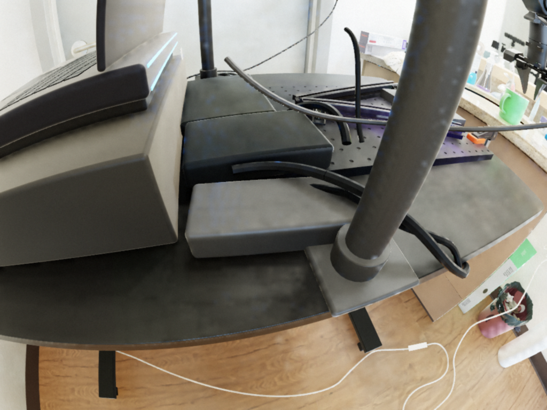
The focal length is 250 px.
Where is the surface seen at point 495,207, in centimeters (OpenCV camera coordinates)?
(30.5, 0.4, 24.2)

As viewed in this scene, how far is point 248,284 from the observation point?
17.4 centimetres

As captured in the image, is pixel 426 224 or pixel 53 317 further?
pixel 426 224

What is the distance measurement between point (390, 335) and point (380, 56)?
1132 millimetres

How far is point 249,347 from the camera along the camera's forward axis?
2.733 ft

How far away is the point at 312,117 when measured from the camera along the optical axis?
0.33 m

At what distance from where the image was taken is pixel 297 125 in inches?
10.46

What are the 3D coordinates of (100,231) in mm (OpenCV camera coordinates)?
(-138, 21, 164)

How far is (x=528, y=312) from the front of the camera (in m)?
0.62

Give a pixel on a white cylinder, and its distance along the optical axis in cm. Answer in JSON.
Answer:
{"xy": [513, 348], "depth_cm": 59.7}

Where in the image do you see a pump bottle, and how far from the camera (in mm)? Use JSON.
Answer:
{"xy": [487, 75], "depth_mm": 678}

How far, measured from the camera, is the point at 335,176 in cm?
18.9

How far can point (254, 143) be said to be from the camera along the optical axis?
235mm

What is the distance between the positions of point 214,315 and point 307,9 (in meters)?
0.99

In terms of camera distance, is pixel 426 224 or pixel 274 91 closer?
pixel 426 224

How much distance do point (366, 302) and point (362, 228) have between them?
0.06m

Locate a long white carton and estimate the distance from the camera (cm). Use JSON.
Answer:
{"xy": [508, 267], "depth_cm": 63.5}

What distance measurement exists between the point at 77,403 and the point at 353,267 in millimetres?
1202

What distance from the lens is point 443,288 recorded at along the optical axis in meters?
0.73

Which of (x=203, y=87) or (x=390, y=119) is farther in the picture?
(x=203, y=87)
